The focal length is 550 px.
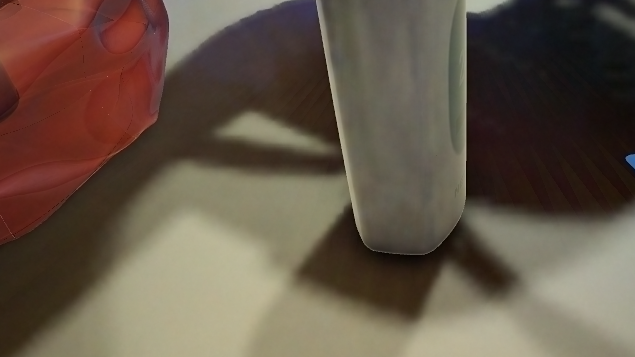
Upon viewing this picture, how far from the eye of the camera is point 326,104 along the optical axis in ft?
0.66

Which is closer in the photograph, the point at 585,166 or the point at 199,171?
the point at 585,166

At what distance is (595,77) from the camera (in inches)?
7.34

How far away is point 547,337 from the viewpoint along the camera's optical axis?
4.41 inches

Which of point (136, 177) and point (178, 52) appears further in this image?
point (178, 52)

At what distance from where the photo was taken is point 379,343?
0.386 feet

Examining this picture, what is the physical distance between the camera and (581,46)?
0.20 m

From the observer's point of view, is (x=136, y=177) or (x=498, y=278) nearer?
(x=498, y=278)

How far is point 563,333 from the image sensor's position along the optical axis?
112 mm

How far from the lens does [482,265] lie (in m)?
0.13

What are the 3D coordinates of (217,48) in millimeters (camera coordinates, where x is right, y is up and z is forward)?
(-47, 61, 259)

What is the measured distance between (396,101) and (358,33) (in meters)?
0.01

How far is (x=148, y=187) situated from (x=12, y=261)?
1.68 inches

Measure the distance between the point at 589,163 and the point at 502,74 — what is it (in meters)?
0.06

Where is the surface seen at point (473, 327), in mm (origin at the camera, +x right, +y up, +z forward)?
(33, -32, 117)

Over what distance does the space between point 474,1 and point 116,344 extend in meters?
0.21

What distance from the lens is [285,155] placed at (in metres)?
0.18
